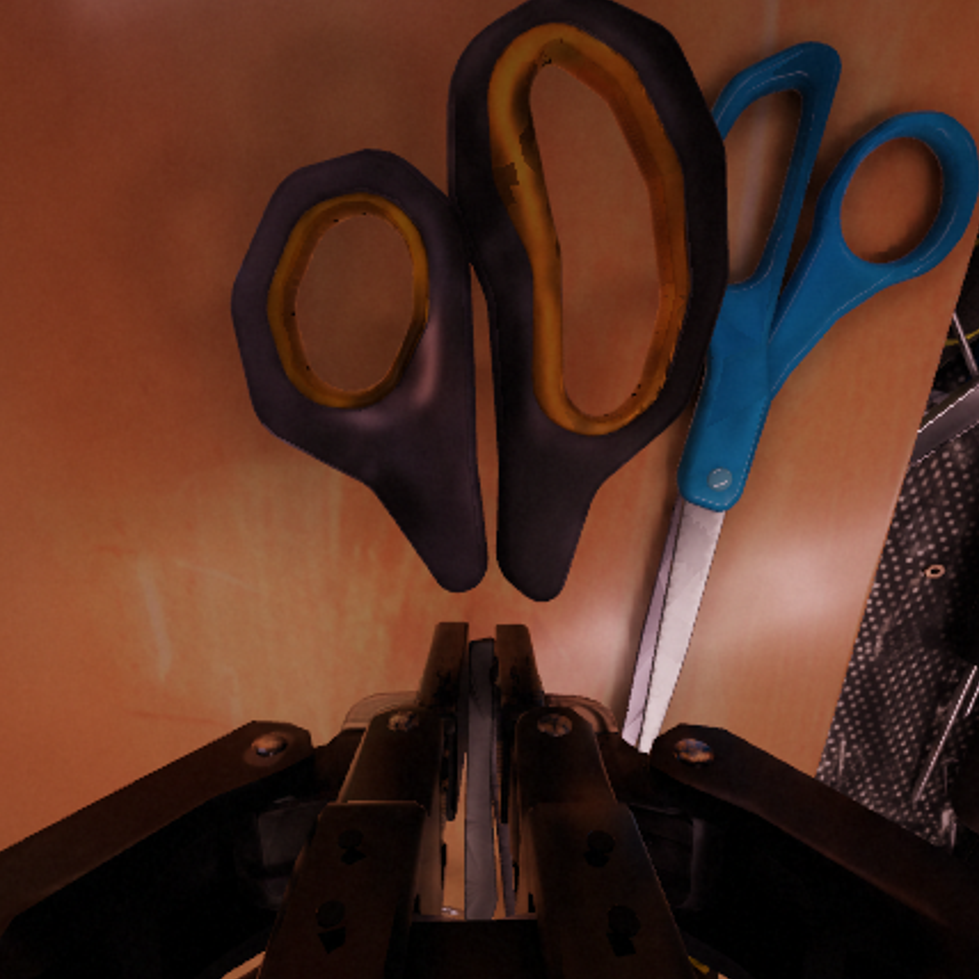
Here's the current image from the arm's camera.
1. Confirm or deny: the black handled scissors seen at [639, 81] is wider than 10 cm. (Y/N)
N
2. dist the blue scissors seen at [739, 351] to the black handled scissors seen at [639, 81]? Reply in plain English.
That's roughly 8.0 cm.
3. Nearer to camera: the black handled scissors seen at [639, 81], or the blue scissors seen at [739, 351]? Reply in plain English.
That's the black handled scissors.
